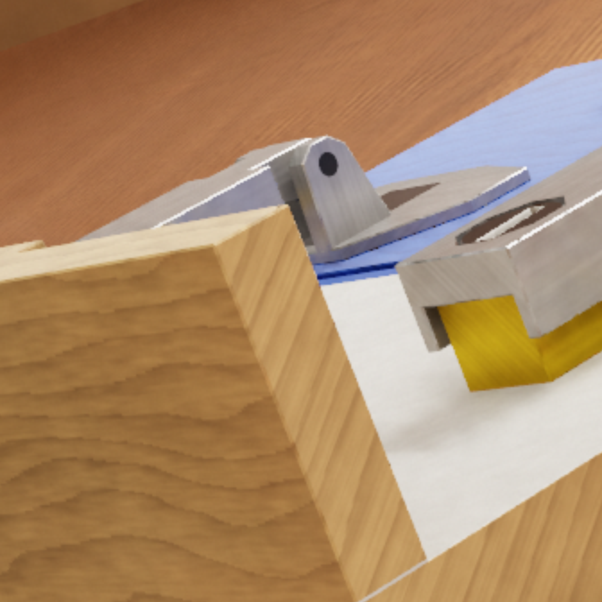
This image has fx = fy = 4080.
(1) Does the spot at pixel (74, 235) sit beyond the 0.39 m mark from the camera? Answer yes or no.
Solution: Yes
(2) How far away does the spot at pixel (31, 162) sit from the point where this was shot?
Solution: 1.102 m
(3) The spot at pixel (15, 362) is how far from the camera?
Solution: 0.486 m
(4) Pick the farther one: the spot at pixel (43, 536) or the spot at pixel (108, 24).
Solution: The spot at pixel (108, 24)
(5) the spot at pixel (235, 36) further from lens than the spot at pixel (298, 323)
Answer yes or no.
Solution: Yes
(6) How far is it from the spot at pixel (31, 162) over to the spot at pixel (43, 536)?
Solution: 0.611 m
